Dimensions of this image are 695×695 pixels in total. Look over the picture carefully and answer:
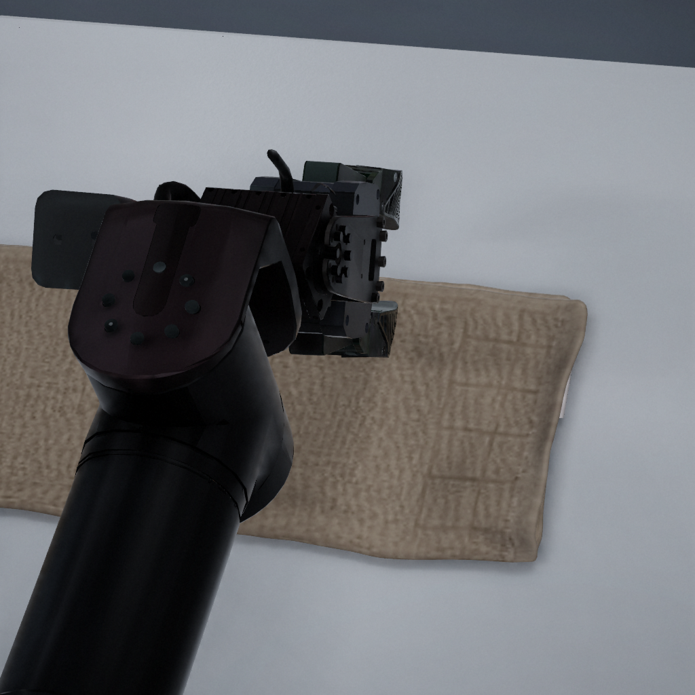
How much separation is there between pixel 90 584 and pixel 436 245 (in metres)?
0.483

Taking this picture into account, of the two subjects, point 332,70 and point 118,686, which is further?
point 332,70

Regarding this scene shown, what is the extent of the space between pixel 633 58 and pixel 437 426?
1.142 m

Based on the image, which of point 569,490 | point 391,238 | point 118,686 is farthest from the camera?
point 391,238

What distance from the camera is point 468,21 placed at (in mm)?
2667

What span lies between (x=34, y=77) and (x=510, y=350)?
369 mm

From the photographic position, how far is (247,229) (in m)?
1.218

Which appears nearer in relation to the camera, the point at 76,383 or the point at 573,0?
the point at 76,383

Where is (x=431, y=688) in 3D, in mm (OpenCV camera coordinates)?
(43, 177, 1455)

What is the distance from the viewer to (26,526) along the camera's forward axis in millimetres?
1555

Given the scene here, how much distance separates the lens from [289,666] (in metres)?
1.478

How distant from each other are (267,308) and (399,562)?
0.886 feet

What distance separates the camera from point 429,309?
1.565 m

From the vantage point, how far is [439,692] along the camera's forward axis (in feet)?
4.767

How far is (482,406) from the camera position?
1526 millimetres

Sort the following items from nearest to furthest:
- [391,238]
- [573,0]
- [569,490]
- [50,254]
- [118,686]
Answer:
1. [118,686]
2. [50,254]
3. [569,490]
4. [391,238]
5. [573,0]

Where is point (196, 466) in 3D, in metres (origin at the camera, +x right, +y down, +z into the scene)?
(-0.064, 0.051, 1.199)

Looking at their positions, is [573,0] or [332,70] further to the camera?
[573,0]

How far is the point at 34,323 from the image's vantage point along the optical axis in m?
1.618

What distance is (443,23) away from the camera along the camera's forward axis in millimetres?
2673

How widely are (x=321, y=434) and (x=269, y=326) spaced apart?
267mm

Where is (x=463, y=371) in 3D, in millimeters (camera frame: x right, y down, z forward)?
(63, 13, 1540)

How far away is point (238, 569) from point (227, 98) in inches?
12.31
